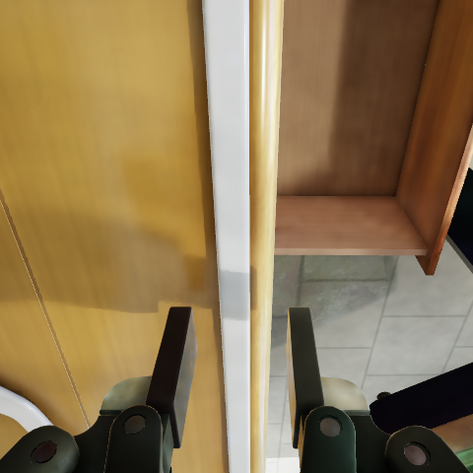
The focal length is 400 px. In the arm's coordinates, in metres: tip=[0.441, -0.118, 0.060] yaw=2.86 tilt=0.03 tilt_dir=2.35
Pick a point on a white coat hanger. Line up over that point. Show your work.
White coat hanger: at (223, 42)
Spot straight below the gripper: (240, 306)
Gap right in the picture ~ -0.002 m
Gap up in the picture ~ 0.088 m
Picture right, in the arm's axes = (cos(yaw), sin(yaw)) = (cos(2.86), sin(2.86)) = (-0.961, 0.278)
Picture up, in the arm's axes = (-sin(yaw), cos(yaw)) = (-0.278, -0.961)
Move = gap right * picture right + gap up * picture up = -0.002 * (-0.961, 0.278) + 0.088 * (-0.278, -0.961) = (-0.023, -0.085) m
Target = tip + move = (0.441, -0.118) + (-0.023, -0.085) = (0.418, -0.203) m
Distance to move = sqrt((-0.023)**2 + (-0.085)**2) = 0.088 m
Lined up to begin with (within 0.02 m)? 0.088 >= 0.02, so no
